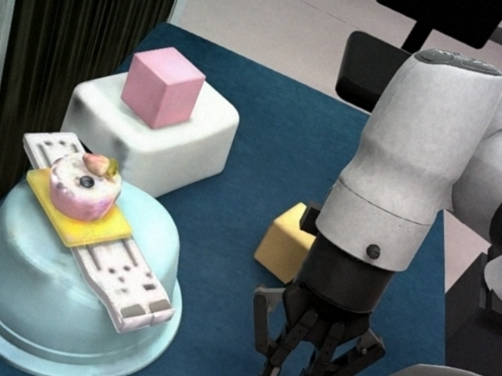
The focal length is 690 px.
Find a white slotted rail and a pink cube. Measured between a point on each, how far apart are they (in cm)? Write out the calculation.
White slotted rail: pixel (125, 261), depth ≈ 67.1 cm
Pink cube: pixel (171, 100), depth ≈ 86.5 cm
Difference across the image ≈ 19.4 cm
Depth difference = 86.5 − 67.1 = 19.4 cm
Straight-line distance = √(difference across the image² + depth difference²) = √(19.4² + 19.4²) = 27.4 cm
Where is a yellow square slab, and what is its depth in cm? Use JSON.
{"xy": [89, 234], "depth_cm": 66.3}
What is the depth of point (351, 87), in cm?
198.7
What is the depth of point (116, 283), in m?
0.647
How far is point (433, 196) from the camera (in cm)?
55.2
